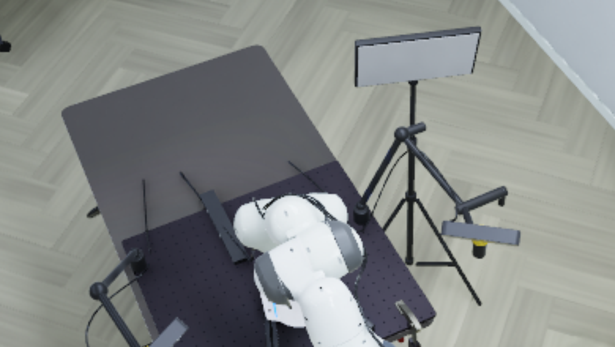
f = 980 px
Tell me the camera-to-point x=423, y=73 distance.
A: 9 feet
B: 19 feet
A
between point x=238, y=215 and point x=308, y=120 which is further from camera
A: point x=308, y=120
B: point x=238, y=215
A
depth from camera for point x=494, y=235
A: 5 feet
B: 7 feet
B
